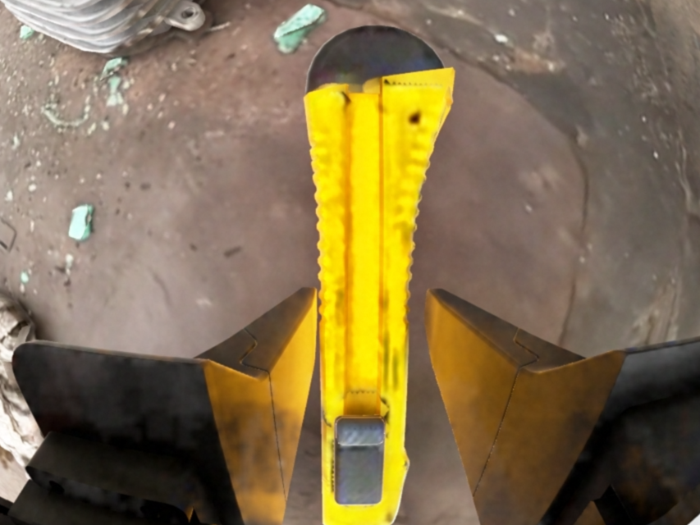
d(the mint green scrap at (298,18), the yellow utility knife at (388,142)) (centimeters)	9.7
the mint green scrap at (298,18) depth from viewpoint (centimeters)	15.2
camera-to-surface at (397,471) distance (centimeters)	10.4
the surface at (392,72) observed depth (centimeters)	10.1
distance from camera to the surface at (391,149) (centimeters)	10.1
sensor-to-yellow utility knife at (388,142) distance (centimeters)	10.1
